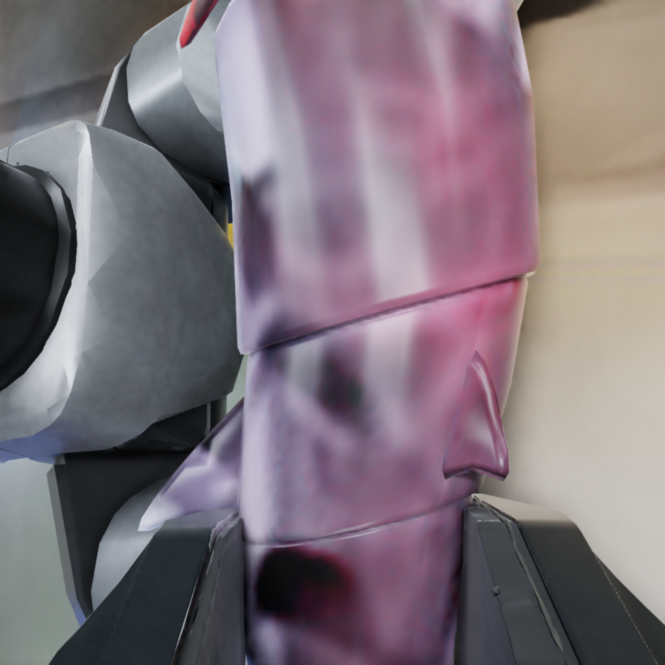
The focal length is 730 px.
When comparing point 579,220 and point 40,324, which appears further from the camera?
point 40,324

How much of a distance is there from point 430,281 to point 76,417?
7.99 inches

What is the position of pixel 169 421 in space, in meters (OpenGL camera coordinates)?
(-0.066, -0.036, -0.293)

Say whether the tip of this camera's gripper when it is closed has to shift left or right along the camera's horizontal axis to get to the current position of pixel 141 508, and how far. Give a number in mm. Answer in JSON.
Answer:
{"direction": "left", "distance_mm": 79}

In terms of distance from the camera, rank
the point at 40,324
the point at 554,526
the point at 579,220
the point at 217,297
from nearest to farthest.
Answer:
the point at 554,526
the point at 579,220
the point at 40,324
the point at 217,297

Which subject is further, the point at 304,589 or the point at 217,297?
the point at 217,297

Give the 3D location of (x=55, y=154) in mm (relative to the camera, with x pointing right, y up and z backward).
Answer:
(-109, 70, -288)

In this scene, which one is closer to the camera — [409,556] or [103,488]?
[409,556]

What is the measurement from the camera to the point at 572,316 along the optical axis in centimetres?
11.9

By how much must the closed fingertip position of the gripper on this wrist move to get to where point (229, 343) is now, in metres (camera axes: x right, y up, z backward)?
(-0.048, 0.023, -0.206)

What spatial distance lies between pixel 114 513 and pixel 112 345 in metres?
0.077

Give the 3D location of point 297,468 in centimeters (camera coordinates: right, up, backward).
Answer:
(-0.4, -1.7, -9.0)

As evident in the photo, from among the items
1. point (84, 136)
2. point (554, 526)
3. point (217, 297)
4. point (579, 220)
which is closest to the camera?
point (554, 526)

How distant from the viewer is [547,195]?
0.126m

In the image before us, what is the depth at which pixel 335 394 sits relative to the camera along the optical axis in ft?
0.291

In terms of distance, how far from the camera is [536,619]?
2.57 inches

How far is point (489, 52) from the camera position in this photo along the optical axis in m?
0.096

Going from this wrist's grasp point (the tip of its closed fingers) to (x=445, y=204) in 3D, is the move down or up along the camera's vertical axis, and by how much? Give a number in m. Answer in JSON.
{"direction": "up", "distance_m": 0.043}

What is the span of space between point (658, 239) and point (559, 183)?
20mm

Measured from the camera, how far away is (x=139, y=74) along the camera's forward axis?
1.132ft

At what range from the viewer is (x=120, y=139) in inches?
11.58

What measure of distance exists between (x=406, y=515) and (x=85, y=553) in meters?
0.239

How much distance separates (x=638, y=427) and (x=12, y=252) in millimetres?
212

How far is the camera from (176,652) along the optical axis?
0.204ft

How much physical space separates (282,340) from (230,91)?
1.51 inches

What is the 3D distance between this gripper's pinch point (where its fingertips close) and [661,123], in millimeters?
80

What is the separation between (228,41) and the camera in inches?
4.14
